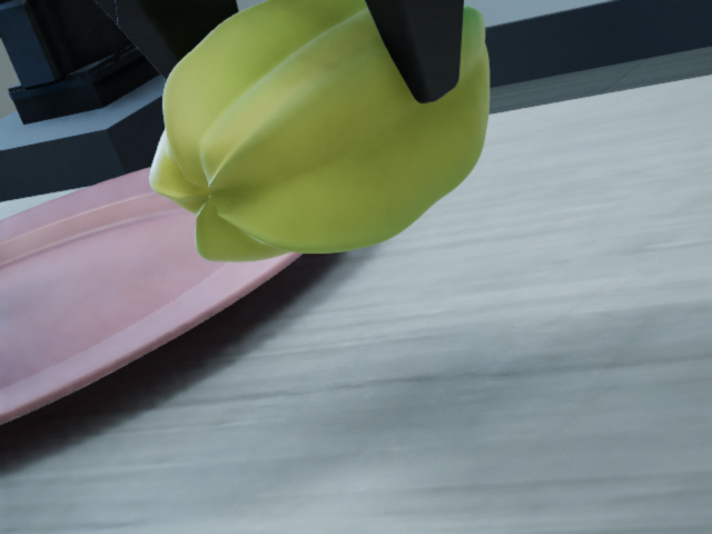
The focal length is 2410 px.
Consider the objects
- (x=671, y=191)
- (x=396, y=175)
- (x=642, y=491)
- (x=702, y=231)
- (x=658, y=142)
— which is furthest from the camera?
(x=658, y=142)

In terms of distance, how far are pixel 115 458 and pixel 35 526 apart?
0.111 ft

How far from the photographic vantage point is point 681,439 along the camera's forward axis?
47.7cm

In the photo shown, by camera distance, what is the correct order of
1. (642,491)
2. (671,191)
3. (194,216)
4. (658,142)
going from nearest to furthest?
(642,491) < (671,191) < (658,142) < (194,216)

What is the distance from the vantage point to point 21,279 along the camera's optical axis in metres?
0.794

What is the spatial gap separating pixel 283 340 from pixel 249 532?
13.0cm

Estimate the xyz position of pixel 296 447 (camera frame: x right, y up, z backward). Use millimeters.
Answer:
(-14, -42, -559)

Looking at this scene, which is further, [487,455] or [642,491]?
[487,455]

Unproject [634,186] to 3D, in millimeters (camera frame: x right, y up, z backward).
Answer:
(76, 22, -655)

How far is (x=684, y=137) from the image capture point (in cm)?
68.2

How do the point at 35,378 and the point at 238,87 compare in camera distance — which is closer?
the point at 238,87

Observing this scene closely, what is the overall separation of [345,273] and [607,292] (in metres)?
0.122

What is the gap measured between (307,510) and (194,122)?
92mm

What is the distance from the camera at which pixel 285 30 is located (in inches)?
19.84

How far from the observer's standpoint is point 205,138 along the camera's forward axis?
481mm

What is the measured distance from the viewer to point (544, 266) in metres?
0.618

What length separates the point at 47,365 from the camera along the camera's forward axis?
26.86 inches

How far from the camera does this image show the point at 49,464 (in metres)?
0.620

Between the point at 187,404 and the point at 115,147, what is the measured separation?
0.446 meters

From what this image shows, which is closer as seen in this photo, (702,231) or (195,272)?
(702,231)

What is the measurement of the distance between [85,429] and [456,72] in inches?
7.30

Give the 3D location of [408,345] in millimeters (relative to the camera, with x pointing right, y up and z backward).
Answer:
(13, -20, -599)

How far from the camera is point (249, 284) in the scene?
2.138 feet
